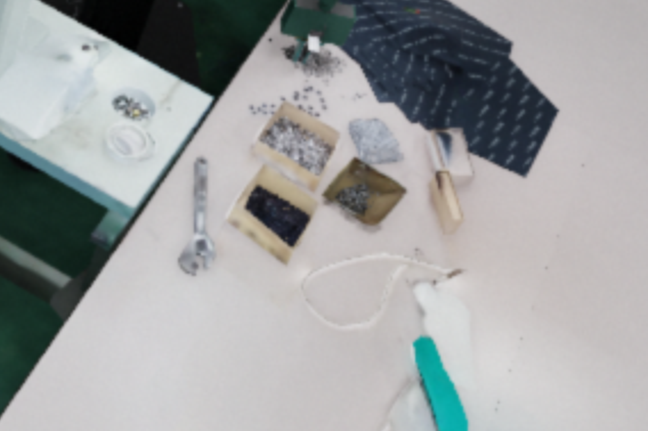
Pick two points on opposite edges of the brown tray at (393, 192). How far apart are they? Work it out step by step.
Actual size ≈ 14.7 cm
Edge pixels: (337, 173), (392, 210)
Size in the image = √((392 − 337)² + (210 − 173)²) = 66 px
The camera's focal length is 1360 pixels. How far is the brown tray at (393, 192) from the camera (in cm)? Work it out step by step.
Depth = focal length × actual size ÷ size in the image = 1360 × 14.7 ÷ 66 = 302.9 cm
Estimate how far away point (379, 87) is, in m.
3.23
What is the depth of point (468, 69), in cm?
334.5
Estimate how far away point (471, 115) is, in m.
3.27
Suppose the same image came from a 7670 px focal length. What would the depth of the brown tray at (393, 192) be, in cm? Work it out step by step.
Depth = focal length × actual size ÷ size in the image = 7670 × 14.7 ÷ 66 = 1708.3 cm
